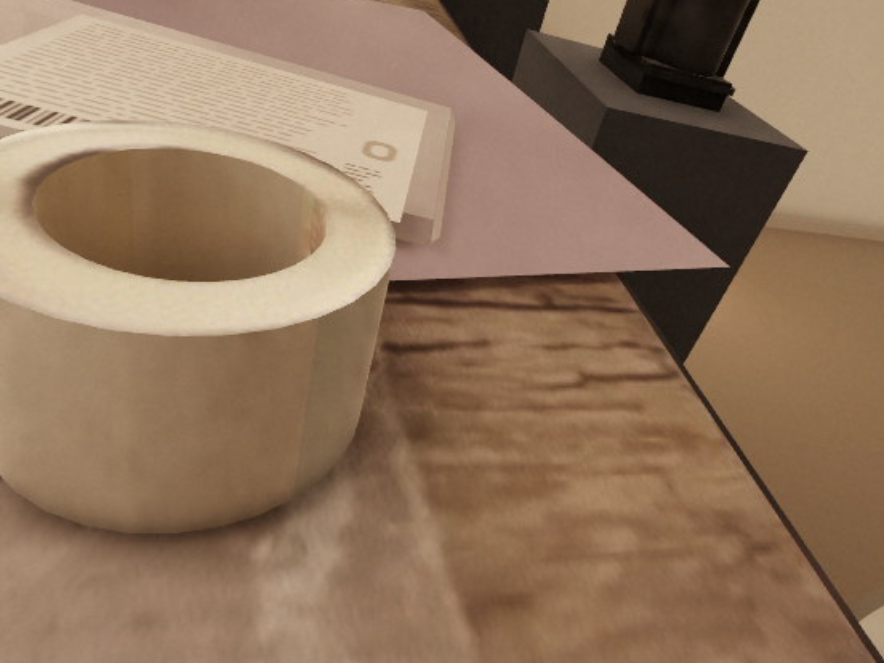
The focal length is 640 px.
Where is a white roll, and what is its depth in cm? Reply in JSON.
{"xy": [140, 343], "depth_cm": 6.3}
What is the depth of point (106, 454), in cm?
7.2
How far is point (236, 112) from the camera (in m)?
0.163
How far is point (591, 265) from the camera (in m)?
0.170
